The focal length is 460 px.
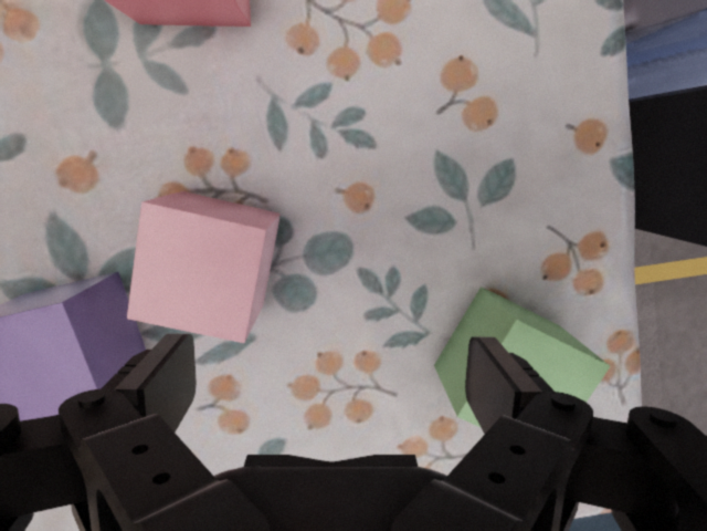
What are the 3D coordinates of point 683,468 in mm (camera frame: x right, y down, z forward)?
(58, 36, 81)

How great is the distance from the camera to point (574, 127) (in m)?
0.317

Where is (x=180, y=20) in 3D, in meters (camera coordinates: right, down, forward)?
(-0.105, -0.149, 0.283)

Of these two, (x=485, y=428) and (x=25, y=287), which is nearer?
(x=485, y=428)

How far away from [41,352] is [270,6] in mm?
250

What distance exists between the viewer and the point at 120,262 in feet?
1.076

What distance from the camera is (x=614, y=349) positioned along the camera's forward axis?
0.360 meters

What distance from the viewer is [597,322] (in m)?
0.353

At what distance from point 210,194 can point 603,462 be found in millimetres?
284

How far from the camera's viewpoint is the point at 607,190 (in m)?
0.327

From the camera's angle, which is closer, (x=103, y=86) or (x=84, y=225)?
(x=103, y=86)

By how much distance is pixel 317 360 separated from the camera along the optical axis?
1.156 feet

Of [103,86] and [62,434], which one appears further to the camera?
[103,86]

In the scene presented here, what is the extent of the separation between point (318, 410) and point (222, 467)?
0.297 ft

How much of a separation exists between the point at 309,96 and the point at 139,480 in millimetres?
280

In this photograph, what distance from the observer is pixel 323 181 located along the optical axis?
0.321 metres

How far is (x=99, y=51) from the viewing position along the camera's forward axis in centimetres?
29.6
